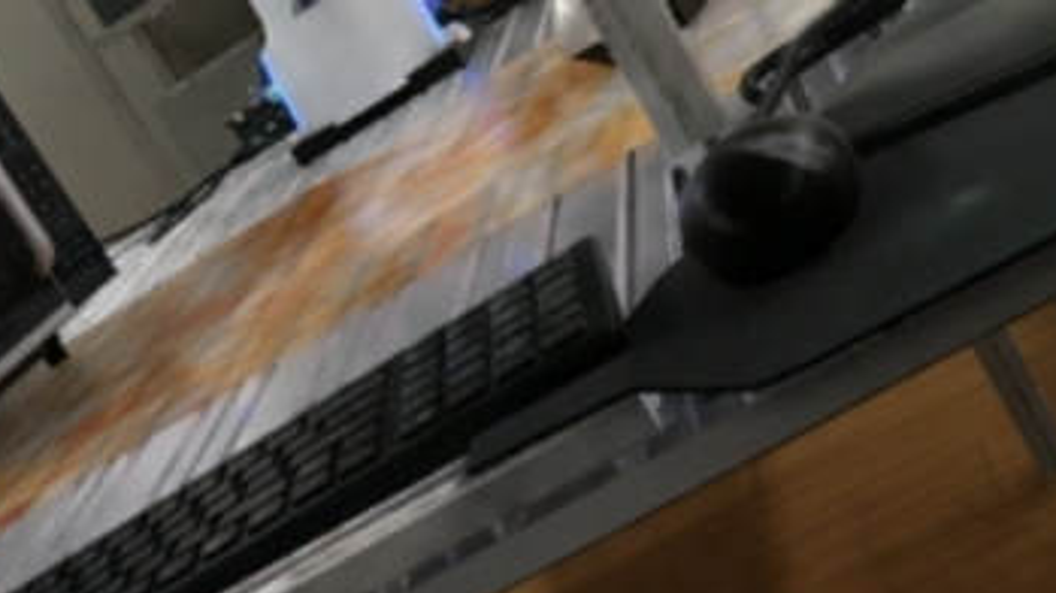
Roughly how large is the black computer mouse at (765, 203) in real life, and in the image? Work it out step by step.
Physical size ≈ 6.1 cm
Endpoints: (700, 269), (839, 130)
Size in pixels = √((839 − 700)² + (269 − 130)²) = 197 px
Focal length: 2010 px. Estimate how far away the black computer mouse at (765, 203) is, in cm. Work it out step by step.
Depth = focal length × physical size / size in pixels = 2010 × 6.1 / 197 = 62.2 cm
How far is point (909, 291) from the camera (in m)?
0.528
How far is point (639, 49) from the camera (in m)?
0.859
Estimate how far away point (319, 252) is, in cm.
123.8
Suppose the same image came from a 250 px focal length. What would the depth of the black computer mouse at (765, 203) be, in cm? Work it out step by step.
Depth = focal length × physical size / size in pixels = 250 × 6.1 / 197 = 7.7 cm
